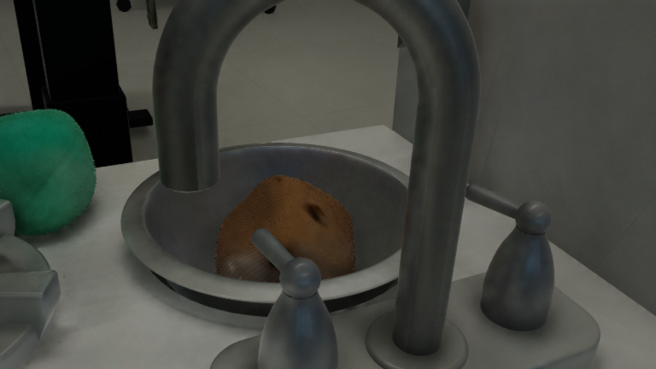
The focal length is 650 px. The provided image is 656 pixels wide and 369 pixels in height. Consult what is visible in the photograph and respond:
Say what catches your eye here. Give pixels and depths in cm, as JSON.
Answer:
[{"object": "tap spout", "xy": [454, 123], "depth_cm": 19.6}, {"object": "tap knob", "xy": [507, 305], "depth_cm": 25.5}]

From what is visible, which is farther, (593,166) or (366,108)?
(366,108)

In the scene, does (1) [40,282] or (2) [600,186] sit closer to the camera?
(1) [40,282]

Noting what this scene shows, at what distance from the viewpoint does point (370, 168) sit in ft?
1.281

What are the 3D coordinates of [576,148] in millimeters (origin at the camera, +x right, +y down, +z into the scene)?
(124, -18, 321)

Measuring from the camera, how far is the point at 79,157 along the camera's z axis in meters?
0.338

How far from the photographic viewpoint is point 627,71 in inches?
11.29

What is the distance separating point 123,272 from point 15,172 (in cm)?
7.3

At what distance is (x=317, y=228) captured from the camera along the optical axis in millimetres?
333

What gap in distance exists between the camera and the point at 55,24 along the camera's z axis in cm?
59.4

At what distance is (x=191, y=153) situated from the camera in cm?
19.7

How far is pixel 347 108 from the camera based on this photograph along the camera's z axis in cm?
177.8

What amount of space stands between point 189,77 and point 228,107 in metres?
1.587

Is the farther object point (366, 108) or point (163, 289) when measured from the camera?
point (366, 108)

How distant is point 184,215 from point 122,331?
114 millimetres

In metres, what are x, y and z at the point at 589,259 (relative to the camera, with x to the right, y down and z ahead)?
(0.132, 0.038, 0.326)

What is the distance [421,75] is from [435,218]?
4.8 cm

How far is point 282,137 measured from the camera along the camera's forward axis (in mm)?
1580
